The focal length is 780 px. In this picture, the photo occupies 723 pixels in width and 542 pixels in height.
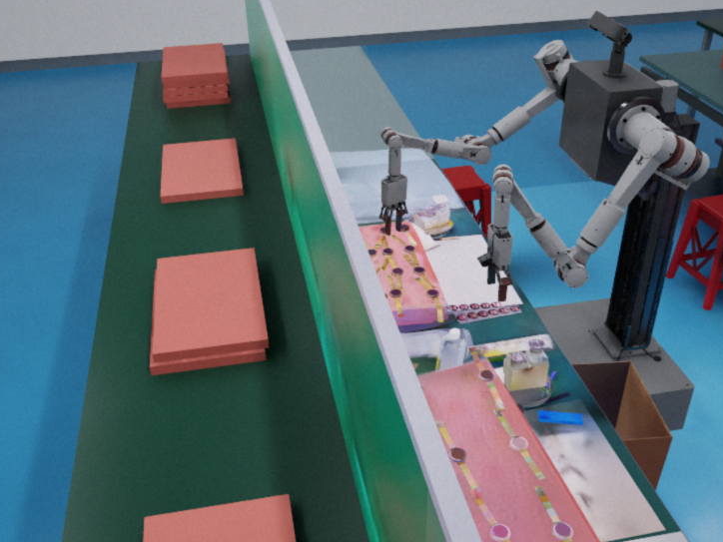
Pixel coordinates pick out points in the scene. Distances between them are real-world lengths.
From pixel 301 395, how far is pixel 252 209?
3.613 ft

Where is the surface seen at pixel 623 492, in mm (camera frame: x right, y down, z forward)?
(602, 509, 1788)

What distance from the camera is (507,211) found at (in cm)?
195.4

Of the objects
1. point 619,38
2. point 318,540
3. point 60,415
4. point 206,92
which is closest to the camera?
point 318,540

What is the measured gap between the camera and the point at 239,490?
1.814 meters

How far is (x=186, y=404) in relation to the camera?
2.065 meters

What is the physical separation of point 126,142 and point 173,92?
1.491ft

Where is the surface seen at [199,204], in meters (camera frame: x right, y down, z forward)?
(-0.634, -0.261, 3.033)

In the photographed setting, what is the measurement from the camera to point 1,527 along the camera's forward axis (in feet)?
8.854

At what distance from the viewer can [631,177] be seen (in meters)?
2.006

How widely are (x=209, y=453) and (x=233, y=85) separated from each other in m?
2.721

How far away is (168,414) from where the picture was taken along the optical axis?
80.05 inches

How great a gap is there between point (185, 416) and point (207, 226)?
1.024 meters

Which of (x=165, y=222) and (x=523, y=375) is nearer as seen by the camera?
(x=523, y=375)

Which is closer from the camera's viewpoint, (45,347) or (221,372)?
(221,372)

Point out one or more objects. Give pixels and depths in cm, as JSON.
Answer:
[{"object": "pink rectangular block", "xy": [414, 306], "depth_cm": 231.0}, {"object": "dispenser bottles", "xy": [527, 370], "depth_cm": 205.0}]

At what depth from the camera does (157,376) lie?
216.3 centimetres

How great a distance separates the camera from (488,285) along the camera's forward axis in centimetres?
251.3
